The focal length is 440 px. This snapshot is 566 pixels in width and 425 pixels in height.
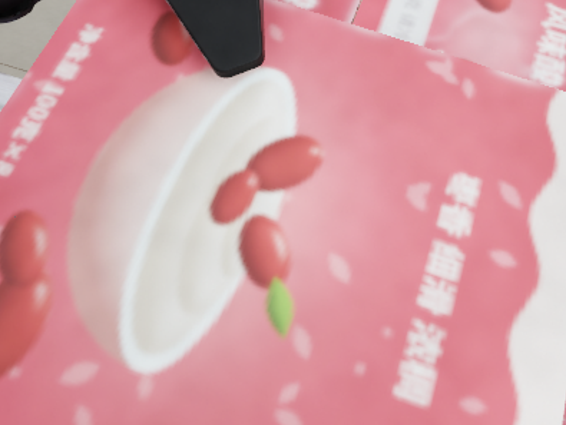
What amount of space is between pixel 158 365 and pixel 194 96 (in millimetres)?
53

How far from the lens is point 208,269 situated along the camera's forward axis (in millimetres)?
91

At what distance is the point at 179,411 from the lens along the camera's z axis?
0.087 metres

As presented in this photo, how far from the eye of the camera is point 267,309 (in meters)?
0.088

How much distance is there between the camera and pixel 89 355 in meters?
0.091

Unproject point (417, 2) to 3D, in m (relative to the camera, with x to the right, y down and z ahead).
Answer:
(0.033, -0.052, 0.097)

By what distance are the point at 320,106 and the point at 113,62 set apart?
0.155ft

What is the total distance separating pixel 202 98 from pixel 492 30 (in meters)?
0.070

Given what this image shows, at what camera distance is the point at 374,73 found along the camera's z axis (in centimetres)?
9.4

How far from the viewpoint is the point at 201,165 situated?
9.5cm

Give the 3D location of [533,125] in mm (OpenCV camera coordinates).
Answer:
(56, -19, 87)

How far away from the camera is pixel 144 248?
0.093 metres

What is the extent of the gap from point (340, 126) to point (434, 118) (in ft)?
0.070

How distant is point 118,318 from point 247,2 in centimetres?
6.8

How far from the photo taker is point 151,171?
9.6 cm

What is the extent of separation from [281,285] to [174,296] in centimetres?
2.0

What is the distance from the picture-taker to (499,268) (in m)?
0.084

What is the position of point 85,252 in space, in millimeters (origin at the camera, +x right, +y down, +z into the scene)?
(-36, 6, 95)
